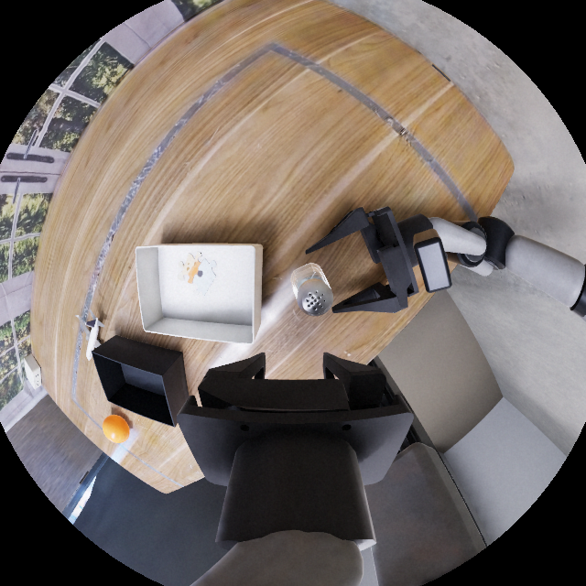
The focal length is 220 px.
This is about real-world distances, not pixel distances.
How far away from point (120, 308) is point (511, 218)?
36.76 inches

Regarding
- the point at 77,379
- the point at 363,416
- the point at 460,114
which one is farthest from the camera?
the point at 77,379

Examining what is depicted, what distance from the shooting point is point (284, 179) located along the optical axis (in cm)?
26.7

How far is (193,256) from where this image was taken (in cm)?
28.4

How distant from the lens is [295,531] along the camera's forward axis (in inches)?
1.32

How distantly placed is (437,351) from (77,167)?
6.338ft

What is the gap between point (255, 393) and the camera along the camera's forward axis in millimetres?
92

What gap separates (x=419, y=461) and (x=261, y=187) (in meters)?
0.511

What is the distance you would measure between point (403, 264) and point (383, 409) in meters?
0.174

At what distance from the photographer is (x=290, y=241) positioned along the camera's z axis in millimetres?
287

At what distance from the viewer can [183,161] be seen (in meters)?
0.256

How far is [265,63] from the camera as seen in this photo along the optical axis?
0.213 meters

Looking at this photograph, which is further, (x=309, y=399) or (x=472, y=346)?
(x=472, y=346)

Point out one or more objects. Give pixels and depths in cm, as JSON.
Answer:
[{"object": "white toy airplane", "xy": [93, 338], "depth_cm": 30.6}, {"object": "black box", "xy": [129, 381], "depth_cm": 34.4}, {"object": "orange ball", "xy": [118, 428], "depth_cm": 34.0}, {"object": "salt shaker", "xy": [311, 271], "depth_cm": 23.7}]

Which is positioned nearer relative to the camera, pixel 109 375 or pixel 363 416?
pixel 363 416

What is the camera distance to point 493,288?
0.676m

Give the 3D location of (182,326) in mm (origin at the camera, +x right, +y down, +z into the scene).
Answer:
(-157, 48, 285)

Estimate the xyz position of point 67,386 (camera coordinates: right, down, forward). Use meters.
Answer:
(-0.704, 0.293, 0.380)
